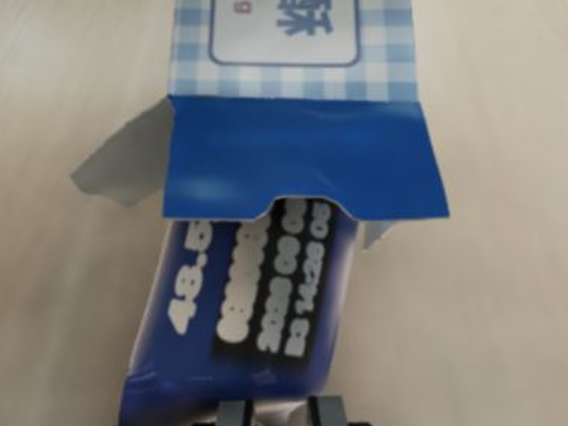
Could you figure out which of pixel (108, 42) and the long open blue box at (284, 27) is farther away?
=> pixel (108, 42)
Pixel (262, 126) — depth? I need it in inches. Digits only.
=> 4.7
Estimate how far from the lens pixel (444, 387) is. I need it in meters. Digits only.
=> 0.159
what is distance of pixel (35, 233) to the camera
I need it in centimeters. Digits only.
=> 19.1
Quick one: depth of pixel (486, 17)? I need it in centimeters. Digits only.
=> 28.5
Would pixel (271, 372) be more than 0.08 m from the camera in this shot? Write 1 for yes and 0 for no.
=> 1
